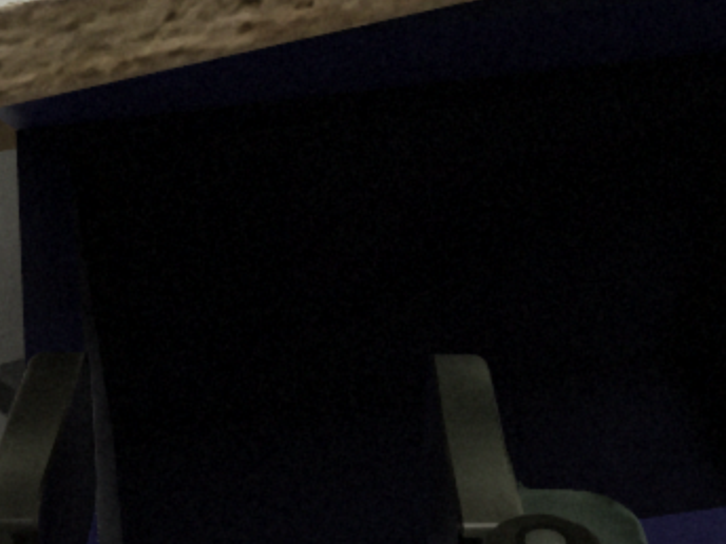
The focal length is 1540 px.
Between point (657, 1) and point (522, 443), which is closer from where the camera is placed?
point (657, 1)

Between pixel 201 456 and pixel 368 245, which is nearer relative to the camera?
pixel 368 245

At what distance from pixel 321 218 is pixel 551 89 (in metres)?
0.061

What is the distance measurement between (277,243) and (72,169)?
5.4cm

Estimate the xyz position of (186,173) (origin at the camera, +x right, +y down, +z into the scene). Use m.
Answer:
(-0.040, -0.022, 0.343)

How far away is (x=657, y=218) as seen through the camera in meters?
0.382

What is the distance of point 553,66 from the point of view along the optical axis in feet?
1.121

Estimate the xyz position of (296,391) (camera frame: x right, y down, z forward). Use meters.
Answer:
(-0.017, 0.031, 0.402)

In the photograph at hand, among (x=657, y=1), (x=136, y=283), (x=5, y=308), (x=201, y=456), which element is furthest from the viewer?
(x=5, y=308)

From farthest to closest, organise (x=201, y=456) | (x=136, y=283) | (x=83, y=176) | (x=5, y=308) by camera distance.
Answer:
(x=5, y=308) > (x=201, y=456) > (x=136, y=283) > (x=83, y=176)

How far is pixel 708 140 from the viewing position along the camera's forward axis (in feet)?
1.202

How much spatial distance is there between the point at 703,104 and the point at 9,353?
0.201 m

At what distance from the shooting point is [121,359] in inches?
15.00

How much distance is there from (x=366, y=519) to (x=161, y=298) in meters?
0.075

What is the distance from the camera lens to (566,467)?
394mm

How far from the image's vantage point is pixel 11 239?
46.1 centimetres

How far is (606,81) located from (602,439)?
100 mm

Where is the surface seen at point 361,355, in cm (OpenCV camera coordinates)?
(0.0, 2.1, 39.7)

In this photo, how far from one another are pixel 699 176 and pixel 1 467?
250 millimetres

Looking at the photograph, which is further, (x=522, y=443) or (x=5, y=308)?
(x=5, y=308)

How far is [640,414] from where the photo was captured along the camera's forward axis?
1.336 ft

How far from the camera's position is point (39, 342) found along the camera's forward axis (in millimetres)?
291

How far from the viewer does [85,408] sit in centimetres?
18.3
